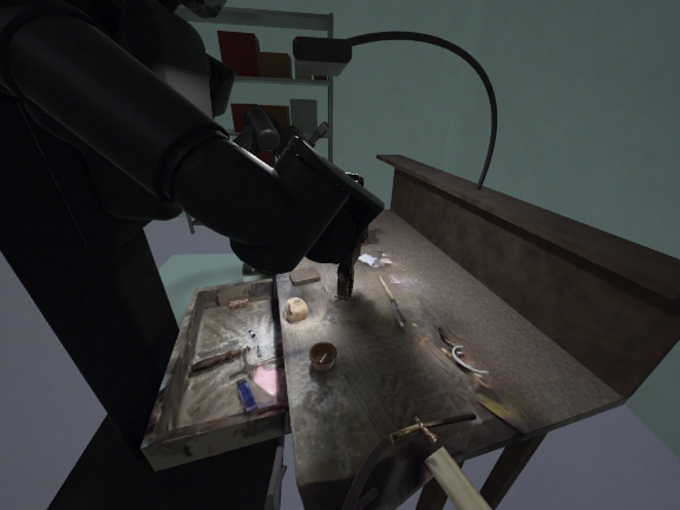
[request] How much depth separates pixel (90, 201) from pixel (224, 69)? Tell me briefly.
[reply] Pixel (224, 69) sits deeper in the scene than pixel (90, 201), by 172 mm.
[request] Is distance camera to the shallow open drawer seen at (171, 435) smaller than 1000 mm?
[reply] Yes
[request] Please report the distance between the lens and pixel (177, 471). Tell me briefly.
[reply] In this image, the depth of pixel (177, 471) is roughly 809 mm.
